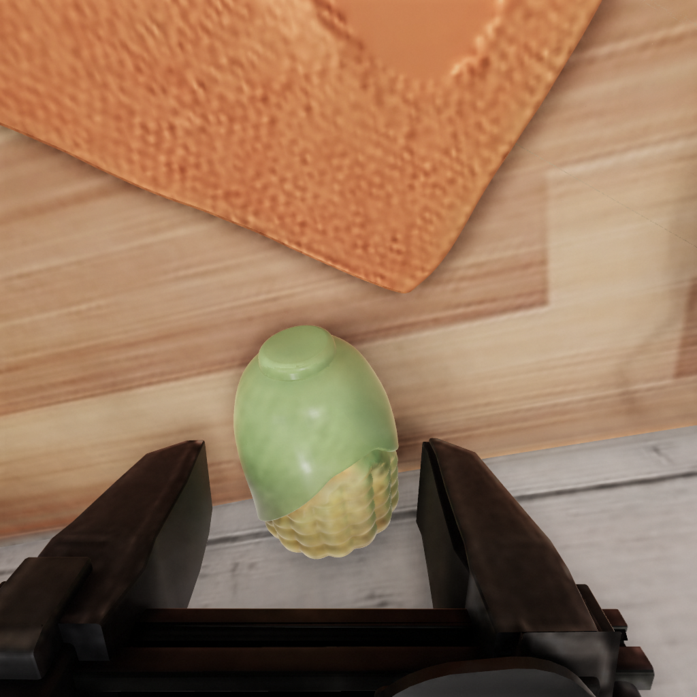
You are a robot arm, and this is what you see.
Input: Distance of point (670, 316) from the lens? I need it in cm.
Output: 11.1 cm
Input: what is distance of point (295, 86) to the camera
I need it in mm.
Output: 77 mm
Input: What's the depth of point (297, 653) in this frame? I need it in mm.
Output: 66 mm
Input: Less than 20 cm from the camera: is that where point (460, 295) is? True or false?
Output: true
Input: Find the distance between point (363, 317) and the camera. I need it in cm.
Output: 11.1 cm
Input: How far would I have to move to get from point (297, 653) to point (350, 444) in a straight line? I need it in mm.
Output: 35 mm
